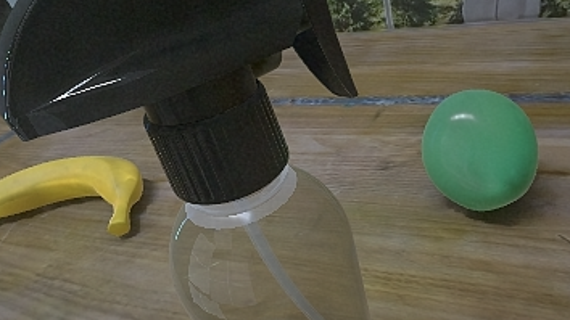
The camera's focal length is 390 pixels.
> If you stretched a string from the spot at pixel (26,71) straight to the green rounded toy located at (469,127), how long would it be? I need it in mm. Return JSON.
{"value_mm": 202}
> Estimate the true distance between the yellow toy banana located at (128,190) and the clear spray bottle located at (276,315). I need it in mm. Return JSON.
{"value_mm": 262}
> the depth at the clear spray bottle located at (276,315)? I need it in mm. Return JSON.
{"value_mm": 101}
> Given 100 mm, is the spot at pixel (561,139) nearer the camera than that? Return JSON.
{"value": false}
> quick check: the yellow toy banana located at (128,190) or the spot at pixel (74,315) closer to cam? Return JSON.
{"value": "spot at pixel (74,315)"}
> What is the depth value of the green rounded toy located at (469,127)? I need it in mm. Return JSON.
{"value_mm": 210}
